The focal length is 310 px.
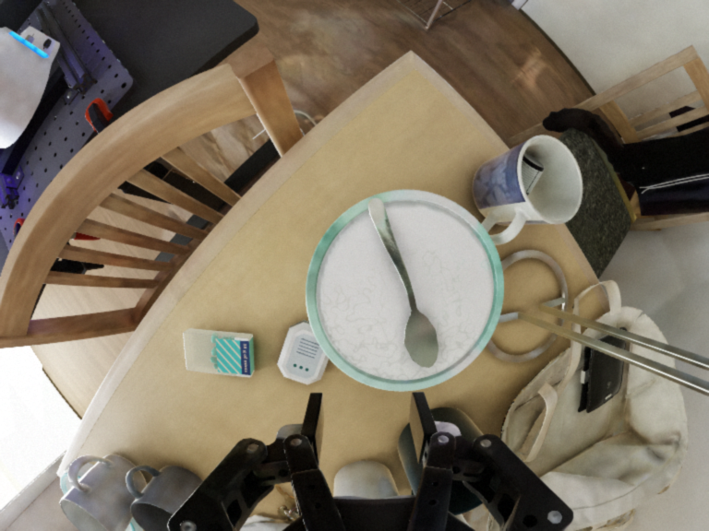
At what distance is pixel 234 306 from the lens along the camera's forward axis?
0.950ft

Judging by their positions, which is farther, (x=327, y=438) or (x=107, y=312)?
(x=107, y=312)

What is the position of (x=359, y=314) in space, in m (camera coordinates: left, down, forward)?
(-0.004, 0.037, 0.229)

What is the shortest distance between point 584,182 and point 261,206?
2.820 feet

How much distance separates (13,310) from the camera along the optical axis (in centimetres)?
19.4

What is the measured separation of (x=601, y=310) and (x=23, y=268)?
2.358ft

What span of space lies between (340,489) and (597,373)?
0.360m

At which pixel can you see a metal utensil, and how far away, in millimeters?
[426, 350], 231 millimeters

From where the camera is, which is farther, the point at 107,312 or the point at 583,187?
the point at 583,187

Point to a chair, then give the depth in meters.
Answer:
(205, 109), 0.208 meters

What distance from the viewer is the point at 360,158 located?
0.952 feet

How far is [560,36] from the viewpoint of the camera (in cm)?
99.4

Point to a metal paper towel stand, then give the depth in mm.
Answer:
(583, 339), 202 mm

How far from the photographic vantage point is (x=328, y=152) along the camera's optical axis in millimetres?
287

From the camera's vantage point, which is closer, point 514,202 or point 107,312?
point 514,202

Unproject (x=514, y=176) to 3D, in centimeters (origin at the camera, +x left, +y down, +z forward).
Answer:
(-12.9, -7.2, 21.7)

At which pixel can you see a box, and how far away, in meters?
(225,357), 0.276 meters

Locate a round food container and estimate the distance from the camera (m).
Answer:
(358,206), 0.222 m

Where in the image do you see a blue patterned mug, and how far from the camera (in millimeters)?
[559,206], 241 millimeters

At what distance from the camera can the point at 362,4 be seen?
0.996 metres

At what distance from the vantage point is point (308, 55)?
1.001m

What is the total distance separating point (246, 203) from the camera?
0.284m

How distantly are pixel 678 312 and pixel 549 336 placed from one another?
28.32 inches
